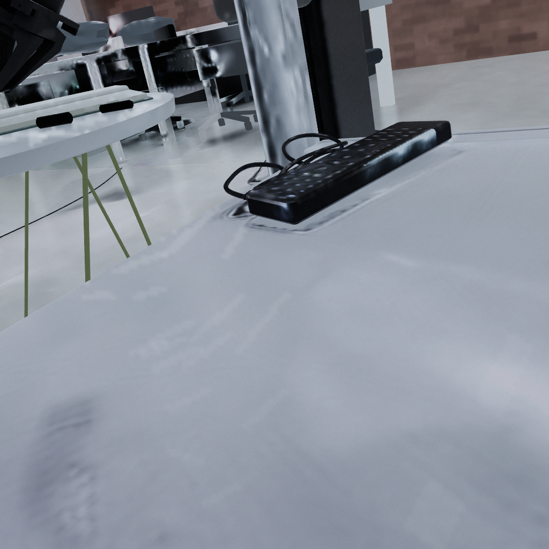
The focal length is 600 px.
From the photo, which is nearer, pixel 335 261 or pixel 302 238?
pixel 335 261

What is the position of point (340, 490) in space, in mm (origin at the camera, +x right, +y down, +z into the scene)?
(18, 58, 161)

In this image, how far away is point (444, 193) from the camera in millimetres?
368

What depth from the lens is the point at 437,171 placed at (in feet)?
1.354

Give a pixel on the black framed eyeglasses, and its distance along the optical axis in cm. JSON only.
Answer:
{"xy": [267, 164], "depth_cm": 45.0}

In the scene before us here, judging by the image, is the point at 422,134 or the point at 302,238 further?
the point at 422,134

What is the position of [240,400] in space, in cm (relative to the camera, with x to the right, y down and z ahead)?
(-1.2, 4.4, 20.8)

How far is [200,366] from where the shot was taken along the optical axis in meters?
0.234

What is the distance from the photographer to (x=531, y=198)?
0.332m

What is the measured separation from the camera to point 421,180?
401 mm

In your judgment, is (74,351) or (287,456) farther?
(74,351)

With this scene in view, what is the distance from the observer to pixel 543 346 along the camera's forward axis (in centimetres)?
20.2

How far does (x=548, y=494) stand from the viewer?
0.146 meters

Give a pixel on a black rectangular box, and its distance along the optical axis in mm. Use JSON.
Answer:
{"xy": [325, 183], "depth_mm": 373}

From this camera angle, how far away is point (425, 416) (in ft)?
0.595

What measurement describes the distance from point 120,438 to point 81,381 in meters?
0.049

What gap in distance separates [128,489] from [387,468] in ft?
0.249

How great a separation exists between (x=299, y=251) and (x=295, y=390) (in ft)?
0.424

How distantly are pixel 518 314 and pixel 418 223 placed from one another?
11.5cm
